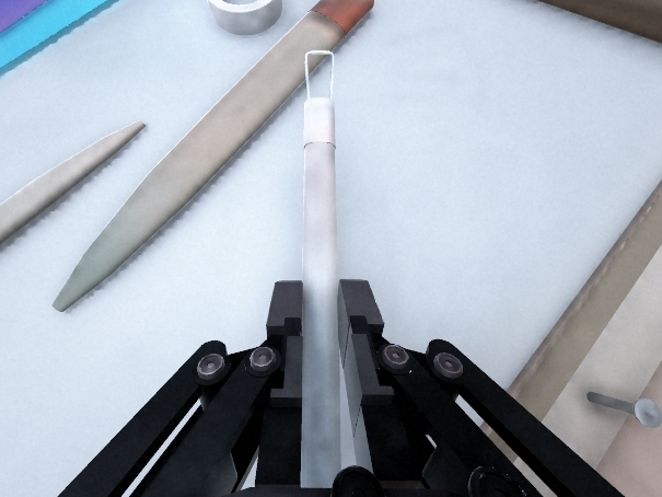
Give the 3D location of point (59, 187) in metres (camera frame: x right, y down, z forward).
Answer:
(-0.138, -0.031, 0.113)

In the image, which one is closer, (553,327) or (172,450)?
(172,450)

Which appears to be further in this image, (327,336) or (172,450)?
(327,336)

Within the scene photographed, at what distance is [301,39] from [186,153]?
0.306ft

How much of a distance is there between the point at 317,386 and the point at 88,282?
11.5 cm

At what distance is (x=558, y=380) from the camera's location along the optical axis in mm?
108

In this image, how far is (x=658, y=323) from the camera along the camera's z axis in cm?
11.5

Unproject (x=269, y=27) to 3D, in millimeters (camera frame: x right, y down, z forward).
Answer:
(-42, -139, 159)

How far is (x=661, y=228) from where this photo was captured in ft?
0.429

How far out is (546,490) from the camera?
0.312ft

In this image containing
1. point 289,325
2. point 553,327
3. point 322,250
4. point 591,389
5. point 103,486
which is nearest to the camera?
point 103,486

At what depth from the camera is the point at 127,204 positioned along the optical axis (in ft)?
0.374

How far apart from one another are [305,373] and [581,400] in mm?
101

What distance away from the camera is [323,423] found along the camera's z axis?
0.235ft

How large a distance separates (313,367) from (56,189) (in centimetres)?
15.1

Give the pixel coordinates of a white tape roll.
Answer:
(252, 21)

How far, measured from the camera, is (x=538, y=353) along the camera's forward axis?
123 millimetres

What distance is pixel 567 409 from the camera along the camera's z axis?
4.04 inches
